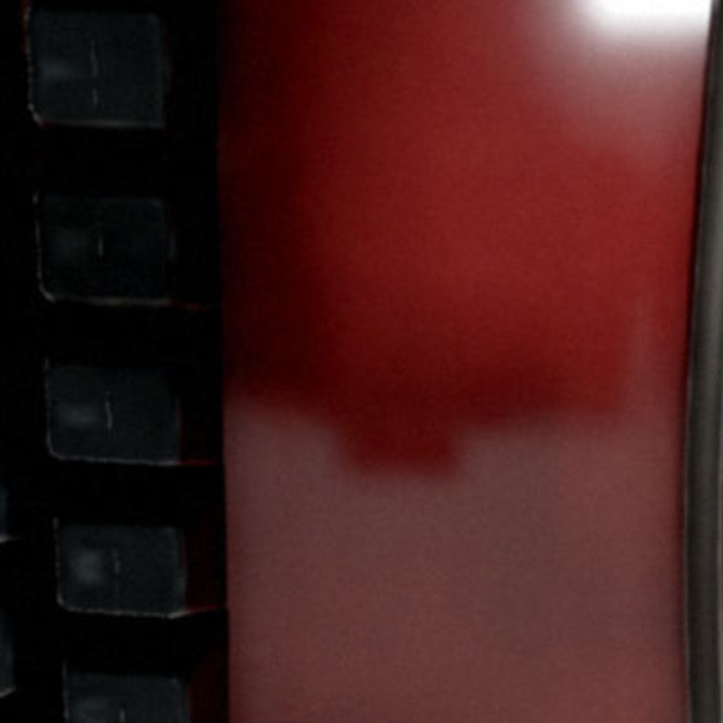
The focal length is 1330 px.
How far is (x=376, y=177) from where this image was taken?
0.462 feet

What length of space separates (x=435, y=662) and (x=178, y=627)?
0.030 metres

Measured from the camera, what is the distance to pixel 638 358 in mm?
145

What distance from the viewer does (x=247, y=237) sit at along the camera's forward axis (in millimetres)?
144

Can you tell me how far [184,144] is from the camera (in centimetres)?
14.1

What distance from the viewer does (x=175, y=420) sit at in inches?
5.59

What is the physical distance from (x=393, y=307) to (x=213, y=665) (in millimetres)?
47

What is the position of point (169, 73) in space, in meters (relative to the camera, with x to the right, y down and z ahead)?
(-0.019, -0.028, 0.131)

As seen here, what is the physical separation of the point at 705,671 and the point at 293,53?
0.083 m

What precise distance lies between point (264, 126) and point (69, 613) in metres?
0.063

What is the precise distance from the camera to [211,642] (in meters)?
0.156

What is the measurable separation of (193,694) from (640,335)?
6.5cm

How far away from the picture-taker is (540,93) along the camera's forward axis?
13.7 centimetres

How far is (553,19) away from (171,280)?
0.047 m

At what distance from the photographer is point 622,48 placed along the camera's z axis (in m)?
0.134

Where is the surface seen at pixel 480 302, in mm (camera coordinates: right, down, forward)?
(13, -6, 144)

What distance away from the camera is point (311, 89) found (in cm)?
13.8

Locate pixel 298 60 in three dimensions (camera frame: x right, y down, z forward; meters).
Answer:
(-0.007, -0.031, 0.137)
